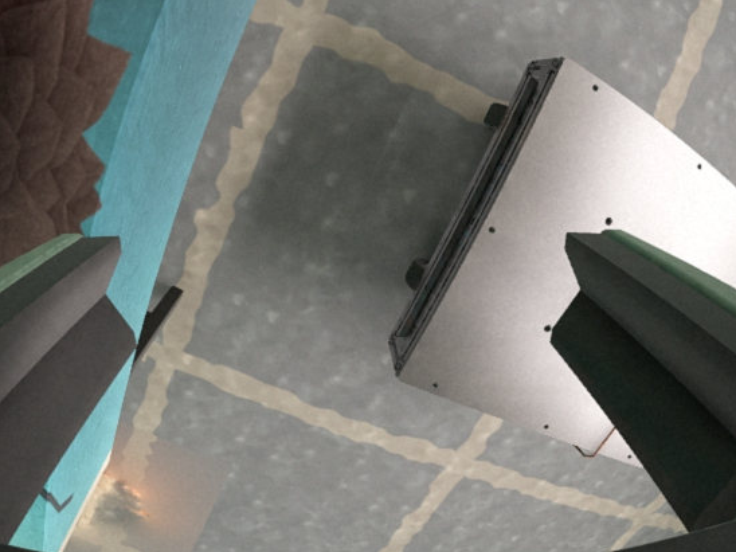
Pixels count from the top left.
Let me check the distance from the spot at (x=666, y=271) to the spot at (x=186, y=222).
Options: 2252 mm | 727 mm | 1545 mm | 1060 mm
1060 mm
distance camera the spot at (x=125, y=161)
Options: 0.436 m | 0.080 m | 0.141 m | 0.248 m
0.248 m
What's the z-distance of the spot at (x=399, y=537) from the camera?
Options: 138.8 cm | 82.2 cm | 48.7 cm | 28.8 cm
138.8 cm
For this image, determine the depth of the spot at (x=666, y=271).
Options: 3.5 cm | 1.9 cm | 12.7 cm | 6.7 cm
6.7 cm
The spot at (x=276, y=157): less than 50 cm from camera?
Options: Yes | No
No
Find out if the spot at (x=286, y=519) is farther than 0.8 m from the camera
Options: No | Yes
Yes
